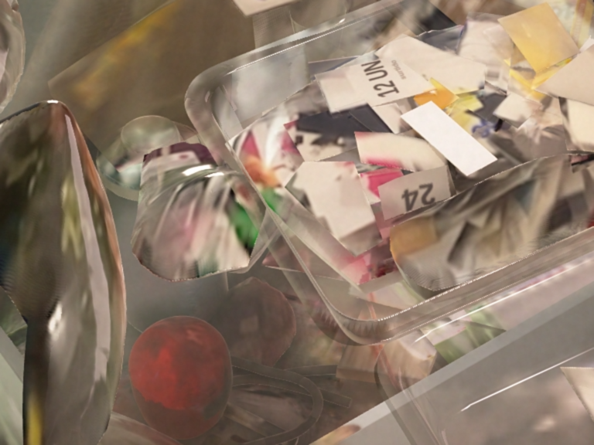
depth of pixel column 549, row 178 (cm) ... 75.2
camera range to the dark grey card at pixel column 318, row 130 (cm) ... 78.8
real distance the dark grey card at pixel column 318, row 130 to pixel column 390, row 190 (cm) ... 5.5
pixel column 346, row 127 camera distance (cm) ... 78.9
